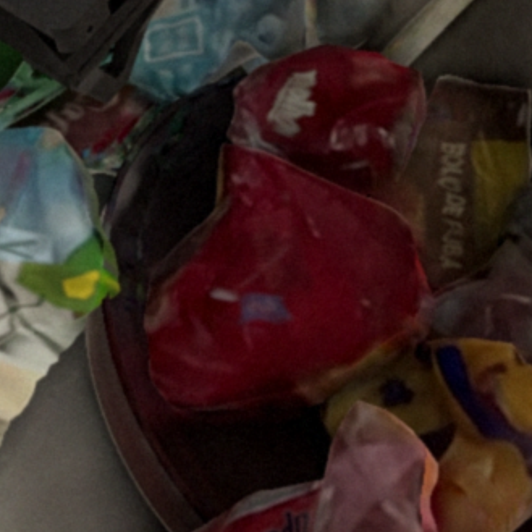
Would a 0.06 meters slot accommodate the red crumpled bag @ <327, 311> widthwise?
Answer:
no
